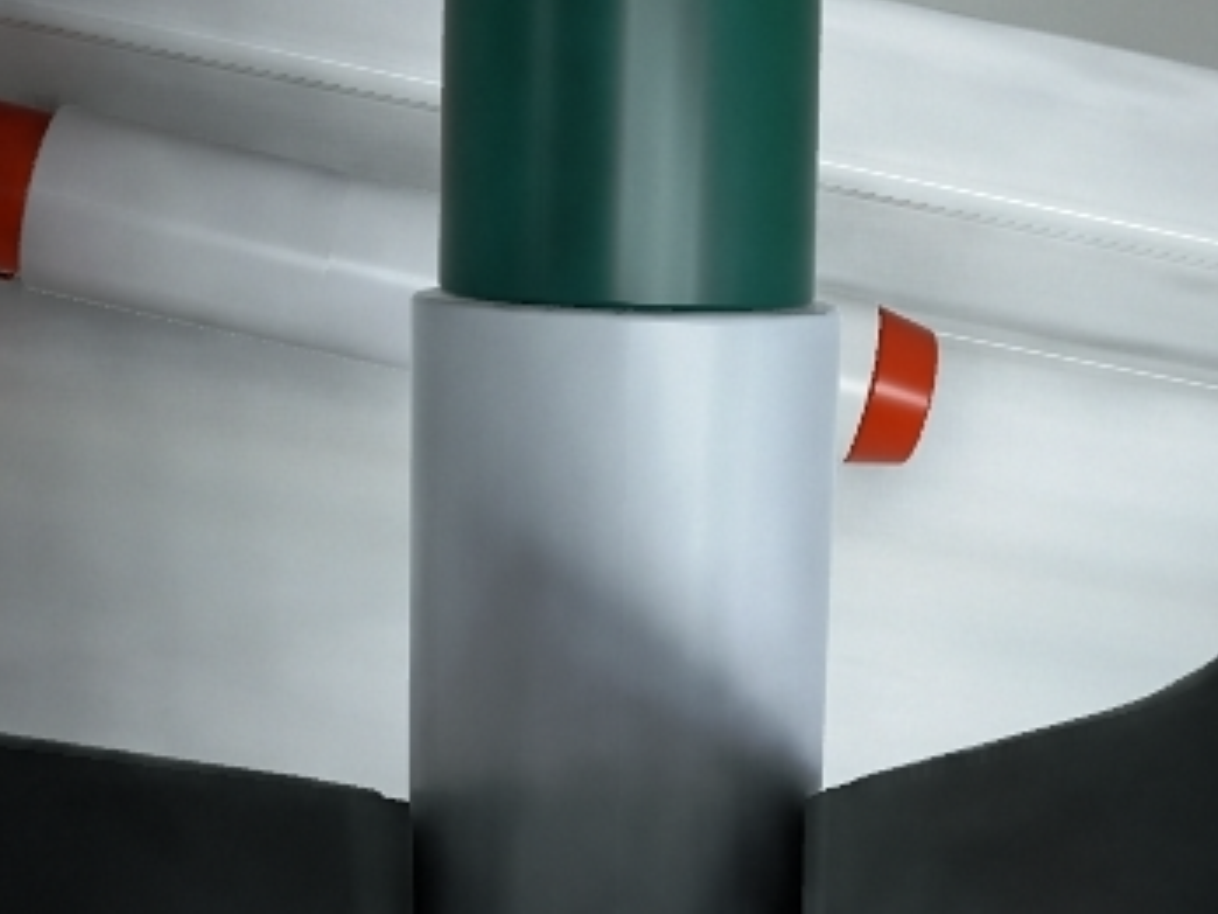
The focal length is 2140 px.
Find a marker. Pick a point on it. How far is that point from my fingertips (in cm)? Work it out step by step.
Where the fingertips would meet: at (595, 880), depth: about 9.9 cm
Marker: at (145, 253), depth: about 21.2 cm
Forward = object depth - fingertip depth = 21.2 - 9.9 = 11.3 cm
Right of the fingertips: about -5.0 cm
Down from the fingertips: about -3.8 cm
Distance = sqrt(forward^2 + right^2 + down^2) = sqrt(11.3^2 + (-5.0)^2 + (-3.8)^2) = 12.9 cm
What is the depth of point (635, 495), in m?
0.089
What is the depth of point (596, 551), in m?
0.089
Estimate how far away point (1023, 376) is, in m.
0.245
